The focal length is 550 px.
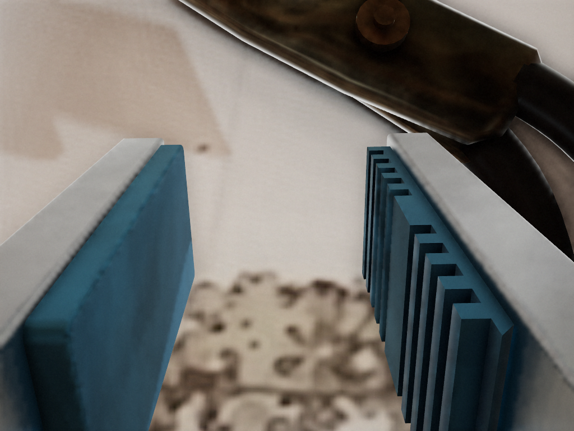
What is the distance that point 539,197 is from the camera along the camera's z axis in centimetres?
11.2

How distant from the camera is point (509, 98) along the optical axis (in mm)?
113

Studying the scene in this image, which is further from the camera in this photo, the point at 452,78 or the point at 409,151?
the point at 452,78

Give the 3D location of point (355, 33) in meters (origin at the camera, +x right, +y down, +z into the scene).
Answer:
(0.014, -0.038, 0.116)

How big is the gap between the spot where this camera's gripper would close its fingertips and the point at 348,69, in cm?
4.5

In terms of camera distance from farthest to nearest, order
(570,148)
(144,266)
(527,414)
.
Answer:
(570,148)
(144,266)
(527,414)

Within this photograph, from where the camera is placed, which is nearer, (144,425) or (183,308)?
(144,425)

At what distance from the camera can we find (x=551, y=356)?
32 millimetres

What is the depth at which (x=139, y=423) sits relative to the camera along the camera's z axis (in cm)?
5.3

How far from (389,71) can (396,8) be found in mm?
13

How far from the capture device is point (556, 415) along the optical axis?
3.1 cm

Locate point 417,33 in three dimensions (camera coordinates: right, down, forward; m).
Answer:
(0.027, -0.038, 0.116)

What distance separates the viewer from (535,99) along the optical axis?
113 mm

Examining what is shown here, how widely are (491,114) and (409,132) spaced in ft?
0.056

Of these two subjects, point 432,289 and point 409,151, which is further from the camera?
point 409,151

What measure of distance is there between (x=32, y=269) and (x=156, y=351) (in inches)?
0.86

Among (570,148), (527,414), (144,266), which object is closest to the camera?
(527,414)

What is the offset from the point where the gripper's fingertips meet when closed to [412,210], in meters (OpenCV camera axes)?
(0.014, 0.000, -0.027)

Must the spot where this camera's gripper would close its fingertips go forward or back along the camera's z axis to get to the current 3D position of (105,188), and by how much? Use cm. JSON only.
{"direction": "back", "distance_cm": 2.4}

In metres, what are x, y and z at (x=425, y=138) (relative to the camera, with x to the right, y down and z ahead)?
(0.019, -0.010, 0.076)

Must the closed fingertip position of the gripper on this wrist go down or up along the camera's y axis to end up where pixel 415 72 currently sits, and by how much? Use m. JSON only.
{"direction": "up", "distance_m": 0.029}

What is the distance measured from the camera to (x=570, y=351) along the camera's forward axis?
0.031 m

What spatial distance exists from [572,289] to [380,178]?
34 millimetres

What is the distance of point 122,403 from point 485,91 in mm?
95

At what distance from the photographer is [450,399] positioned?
0.131 feet

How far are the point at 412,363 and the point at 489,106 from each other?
7.5cm

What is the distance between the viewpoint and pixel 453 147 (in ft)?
0.382
